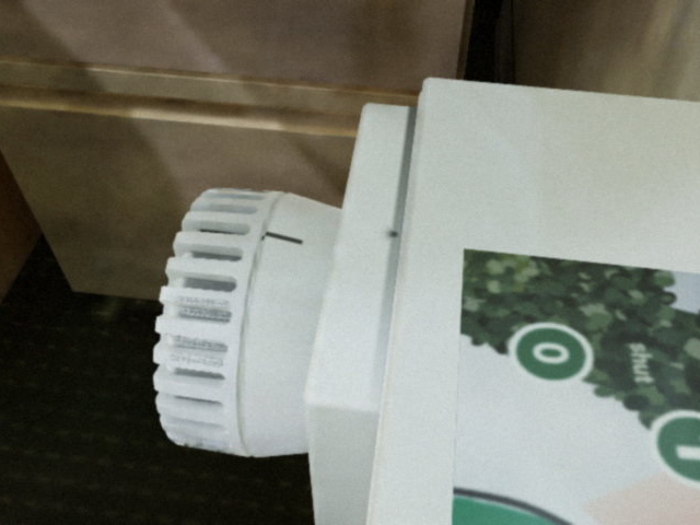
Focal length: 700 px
**Camera-to-point at (58, 189) range? Tell me briefly.**
Roughly 64.2 centimetres.

**How far is the point at (86, 107) from where the picture was taken? Tell me briefly.**
Depth: 56.7 centimetres.

**Which is closer: the point at (179, 310), the point at (392, 363)? Tell me briefly.**
Should be the point at (392, 363).

**whether the point at (458, 261) is farther from the viewer than the point at (287, 451)
True or false?**
False.

**How much is the distance from the point at (392, 363) to the point at (179, 310)? Tell me briefly.**
Close to 4.9 centimetres.

**Find the real distance, not the image one, between the point at (419, 456) and the point at (86, 107). Tell me briefly.**
Straight line: 54.2 centimetres.

**I'd like the distance from the camera to the point at (419, 456). Tell me briefly.**
It's about 9.7 centimetres away.

